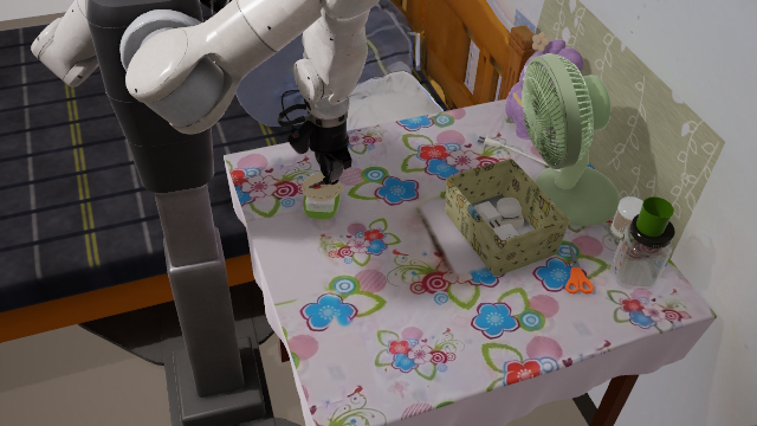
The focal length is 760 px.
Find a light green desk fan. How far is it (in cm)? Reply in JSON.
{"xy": [573, 104], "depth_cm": 138.5}
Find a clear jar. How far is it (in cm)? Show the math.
Position in the image: (641, 259)
Opposite edges: (616, 250), (662, 270)
Size in pixels = √((662 - 616)² + (270 - 250)²) = 50 px
True size ≈ 9.1 cm
Distance = focal length × true size / size in pixels = 760 × 9.1 / 50 = 138.3 cm
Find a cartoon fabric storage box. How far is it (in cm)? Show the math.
Position in the image: (492, 182)
Opposite edges: (471, 169), (541, 260)
Size in pixels = √((541 - 471)² + (260 - 169)²) = 115 px
True size ≈ 23.0 cm
Distance = focal length × true size / size in pixels = 760 × 23.0 / 115 = 152.0 cm
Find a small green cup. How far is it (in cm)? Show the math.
Position in the image: (652, 210)
Opposite edges: (644, 234), (662, 198)
Size in pixels = √((662 - 644)² + (234 - 198)²) = 40 px
True size ≈ 7.2 cm
Distance = focal length × true size / size in pixels = 760 × 7.2 / 40 = 136.8 cm
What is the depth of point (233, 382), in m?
1.918
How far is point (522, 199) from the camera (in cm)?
158.2
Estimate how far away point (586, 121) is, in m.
1.398
